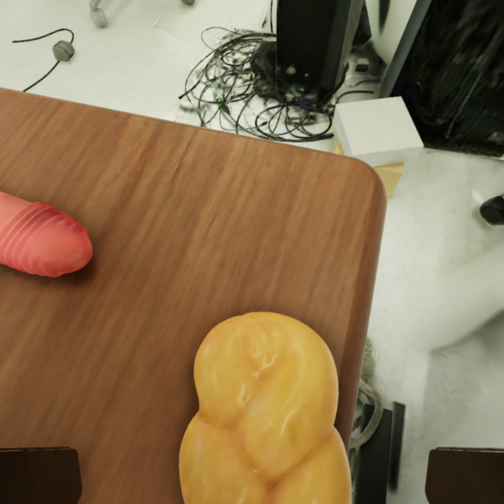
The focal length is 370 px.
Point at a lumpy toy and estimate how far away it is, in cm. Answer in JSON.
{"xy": [261, 449], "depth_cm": 7.9}
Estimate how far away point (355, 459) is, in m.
0.75
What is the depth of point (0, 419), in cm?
10.6
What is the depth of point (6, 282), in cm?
12.6
